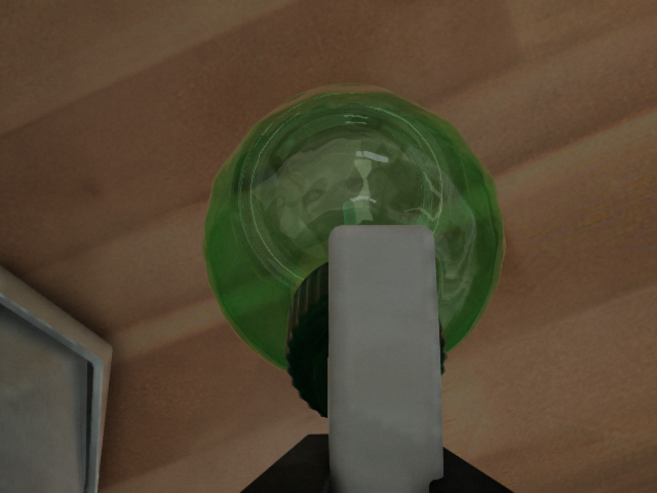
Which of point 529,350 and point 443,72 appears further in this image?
point 529,350

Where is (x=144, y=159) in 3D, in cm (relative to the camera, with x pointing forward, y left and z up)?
(26.4, 6.4, 3.0)

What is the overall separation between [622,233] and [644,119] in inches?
1.62

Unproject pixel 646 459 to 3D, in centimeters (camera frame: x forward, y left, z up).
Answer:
(30.4, -12.7, -8.5)

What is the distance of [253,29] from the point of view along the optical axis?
25.0 cm

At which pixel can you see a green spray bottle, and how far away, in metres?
(316,214), 0.174 metres

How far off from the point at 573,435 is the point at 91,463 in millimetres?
185

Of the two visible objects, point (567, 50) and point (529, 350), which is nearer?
point (567, 50)

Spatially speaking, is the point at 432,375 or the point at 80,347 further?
the point at 80,347

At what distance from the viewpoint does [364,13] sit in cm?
24.9

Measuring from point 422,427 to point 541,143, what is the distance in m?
0.190

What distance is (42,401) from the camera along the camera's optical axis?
0.236 m

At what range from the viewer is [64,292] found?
28.0 cm

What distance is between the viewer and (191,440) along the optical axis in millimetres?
301

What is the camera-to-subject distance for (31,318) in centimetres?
26.0

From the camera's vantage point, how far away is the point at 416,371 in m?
0.094

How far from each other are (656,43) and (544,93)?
0.039 m

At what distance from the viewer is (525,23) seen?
250 mm
